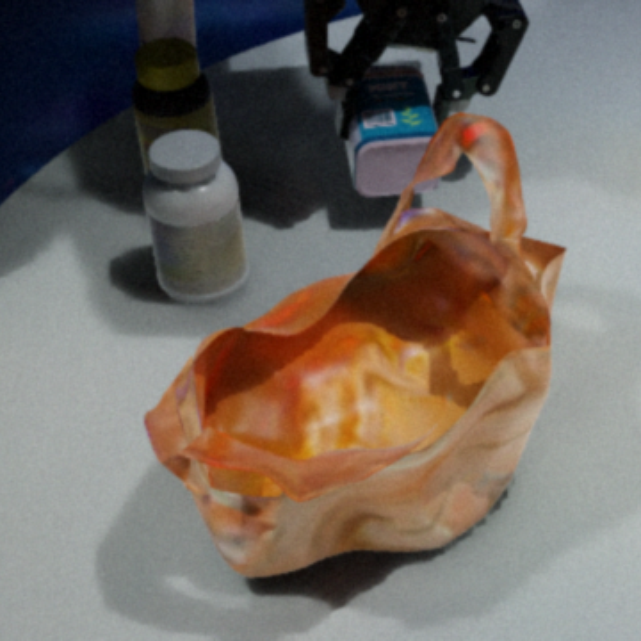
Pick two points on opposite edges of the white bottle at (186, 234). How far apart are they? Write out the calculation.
True size: about 5.4 cm
Edge pixels: (151, 239), (242, 227)
Size in pixels = sqrt((242 - 151)^2 + (239 - 227)^2) = 92 px
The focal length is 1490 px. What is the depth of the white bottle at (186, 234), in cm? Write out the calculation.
Distance from the camera = focal length * true size / size in pixels = 1490 * 5.4 / 92 = 87.5 cm
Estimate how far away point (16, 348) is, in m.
0.886
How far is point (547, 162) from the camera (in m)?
1.034
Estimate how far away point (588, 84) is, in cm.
111.1
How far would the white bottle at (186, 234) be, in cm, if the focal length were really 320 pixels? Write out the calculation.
Distance from the camera = focal length * true size / size in pixels = 320 * 5.4 / 92 = 18.8 cm
